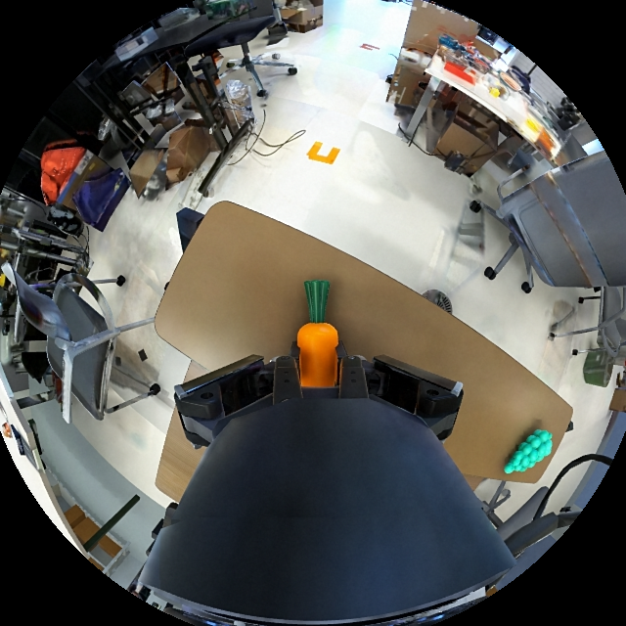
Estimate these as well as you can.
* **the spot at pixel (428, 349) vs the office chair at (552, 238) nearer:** The spot at pixel (428, 349)
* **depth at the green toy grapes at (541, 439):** 16 cm
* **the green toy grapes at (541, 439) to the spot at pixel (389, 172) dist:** 127 cm
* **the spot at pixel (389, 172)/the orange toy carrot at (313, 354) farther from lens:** The spot at pixel (389, 172)
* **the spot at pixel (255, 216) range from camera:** 19 cm
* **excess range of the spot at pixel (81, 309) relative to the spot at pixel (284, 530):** 53 cm
